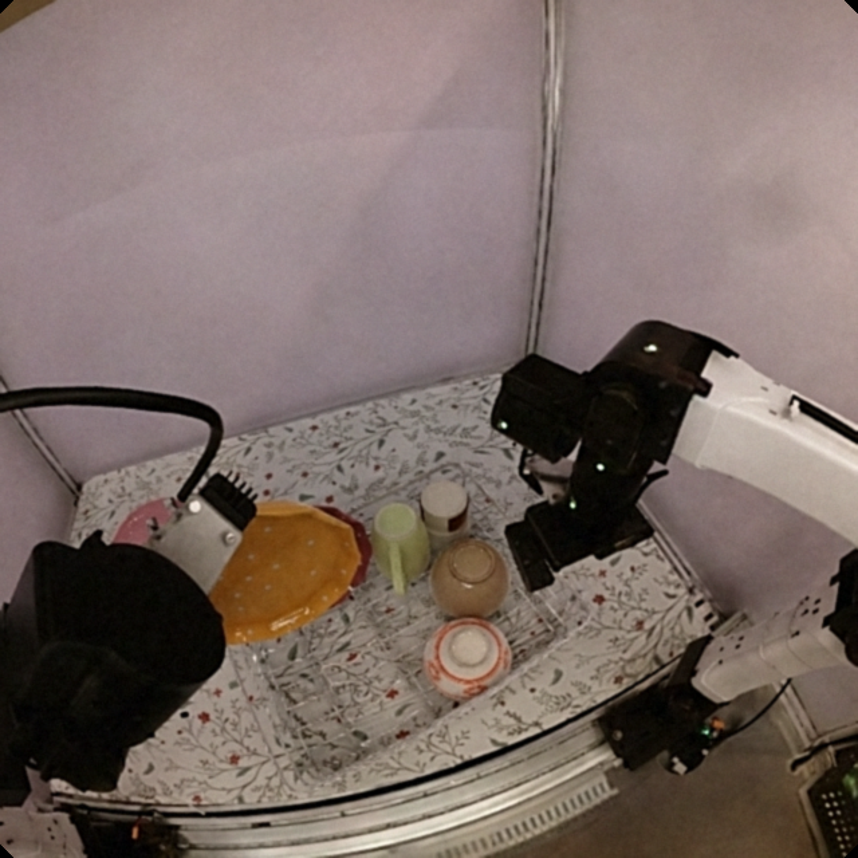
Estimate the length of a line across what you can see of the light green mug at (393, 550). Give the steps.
Actual size ≈ 7.7 cm
Endpoints: (374, 555), (428, 542)
Apparent size = √((428 - 374)² + (555 - 542)²) = 56 px
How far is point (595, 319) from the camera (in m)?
0.738
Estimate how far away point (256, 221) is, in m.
0.594
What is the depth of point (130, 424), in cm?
73.7
